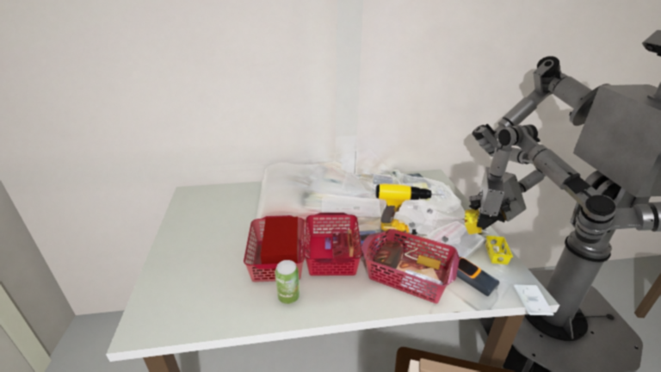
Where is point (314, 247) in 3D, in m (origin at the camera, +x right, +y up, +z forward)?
(-0.055, -0.214, 1.263)

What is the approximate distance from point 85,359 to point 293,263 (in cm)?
138.5

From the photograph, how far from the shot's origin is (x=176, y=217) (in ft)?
4.632

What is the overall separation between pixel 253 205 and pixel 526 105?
116.6 centimetres

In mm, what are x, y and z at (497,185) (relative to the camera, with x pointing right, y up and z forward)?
(476, 1, 1031)

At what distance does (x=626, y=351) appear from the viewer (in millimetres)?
1416

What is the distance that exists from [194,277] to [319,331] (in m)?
0.438

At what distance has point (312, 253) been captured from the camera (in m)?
1.237

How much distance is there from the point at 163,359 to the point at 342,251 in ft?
1.982

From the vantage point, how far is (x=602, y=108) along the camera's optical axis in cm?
116.3

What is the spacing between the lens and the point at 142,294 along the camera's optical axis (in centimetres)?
108.5

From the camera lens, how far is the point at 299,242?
1.287 meters

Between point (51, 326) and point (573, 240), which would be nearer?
point (573, 240)

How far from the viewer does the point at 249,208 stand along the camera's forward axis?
1.463m

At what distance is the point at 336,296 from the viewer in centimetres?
108.3

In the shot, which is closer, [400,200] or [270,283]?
[270,283]

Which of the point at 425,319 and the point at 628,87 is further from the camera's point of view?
the point at 628,87

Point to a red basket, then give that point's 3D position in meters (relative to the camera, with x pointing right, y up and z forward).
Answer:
[391,280], at (0.183, -0.284, 1.093)

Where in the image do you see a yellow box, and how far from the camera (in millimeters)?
(472, 220), 1170 millimeters

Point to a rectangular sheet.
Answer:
[330, 201]
